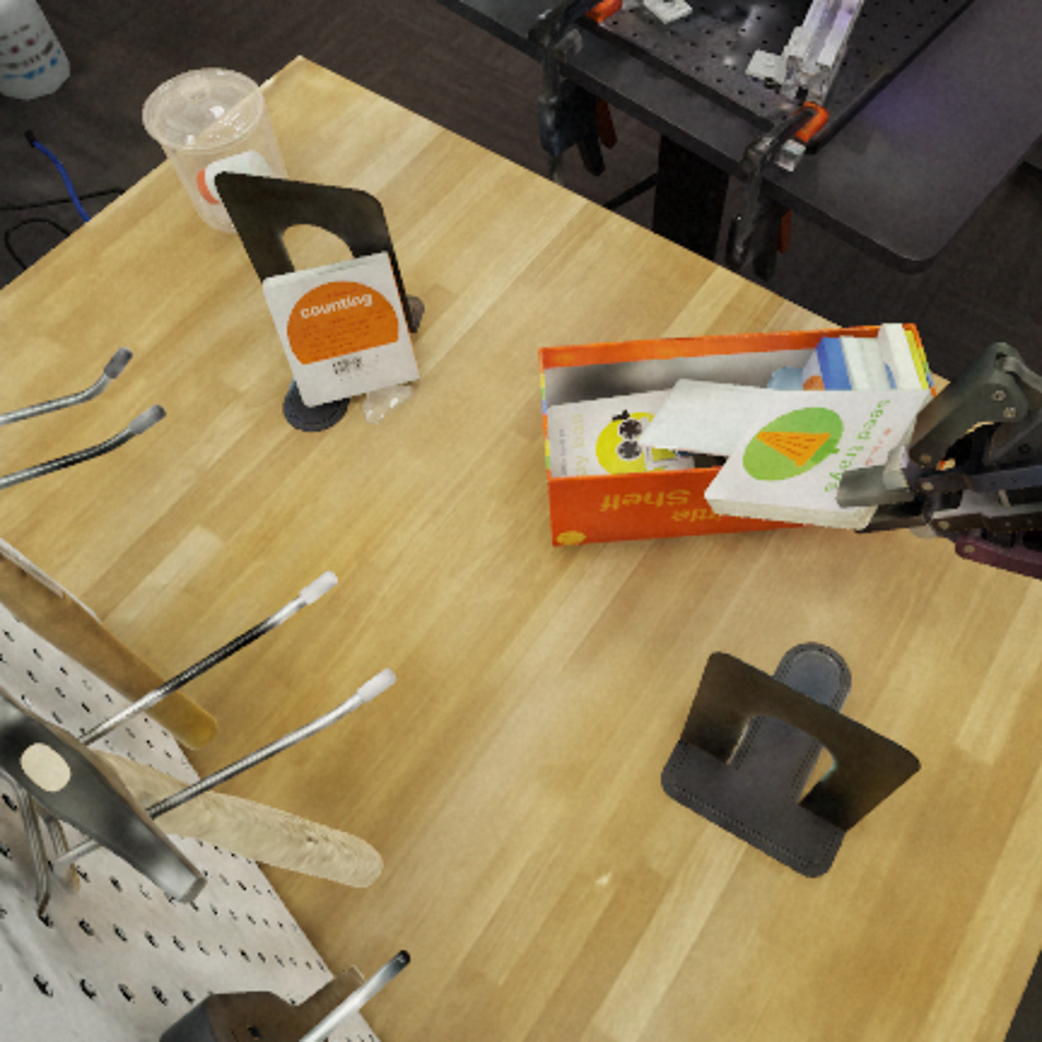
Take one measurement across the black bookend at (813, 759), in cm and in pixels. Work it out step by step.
Real span ≈ 11.8 cm
Edges: (697, 692), (882, 800)
Span in pixels = sqrt((882 - 697)^2 + (800 - 692)^2) = 214 px
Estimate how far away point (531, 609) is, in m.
0.67
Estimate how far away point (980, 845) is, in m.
0.60
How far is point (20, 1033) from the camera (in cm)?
21.6
